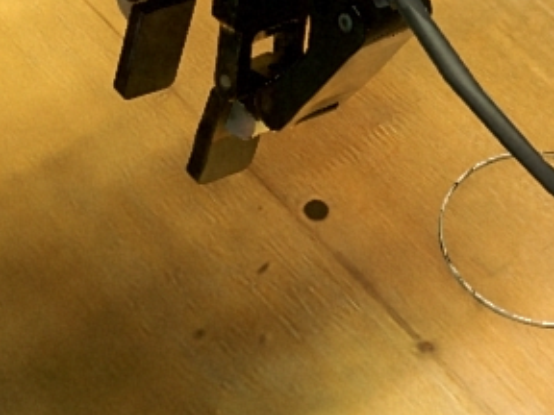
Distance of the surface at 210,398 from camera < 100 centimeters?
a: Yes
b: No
a
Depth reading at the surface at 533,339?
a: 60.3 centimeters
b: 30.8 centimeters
a
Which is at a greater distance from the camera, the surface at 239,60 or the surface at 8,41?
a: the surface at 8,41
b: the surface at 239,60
a
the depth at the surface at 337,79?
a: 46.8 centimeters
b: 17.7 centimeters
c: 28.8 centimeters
a
